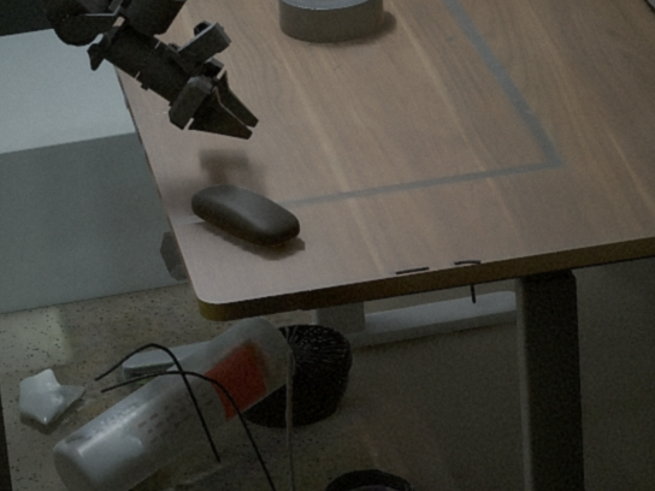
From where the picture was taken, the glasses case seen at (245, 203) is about 4.36 metres away.
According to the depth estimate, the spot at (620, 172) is 4.46 metres from the camera.
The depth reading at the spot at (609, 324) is 5.95 metres.
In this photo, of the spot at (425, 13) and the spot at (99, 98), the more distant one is the spot at (99, 98).
